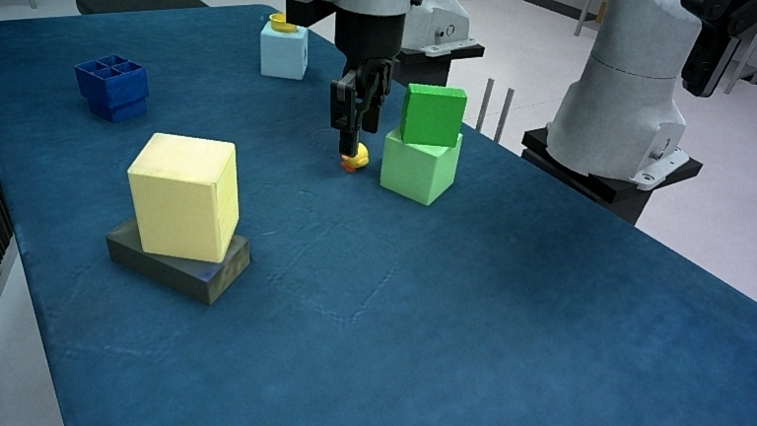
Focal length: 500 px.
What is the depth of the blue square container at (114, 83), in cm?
69.4
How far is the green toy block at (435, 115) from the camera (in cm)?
56.6
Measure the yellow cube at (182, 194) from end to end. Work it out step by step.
Real span ≈ 10.4 cm
Endpoints: (174, 256), (190, 137)
Span in the image = √((190 − 174)² + (256 − 137)²) = 120 px
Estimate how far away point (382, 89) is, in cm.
60.4
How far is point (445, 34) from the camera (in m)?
1.024
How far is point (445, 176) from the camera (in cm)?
60.6
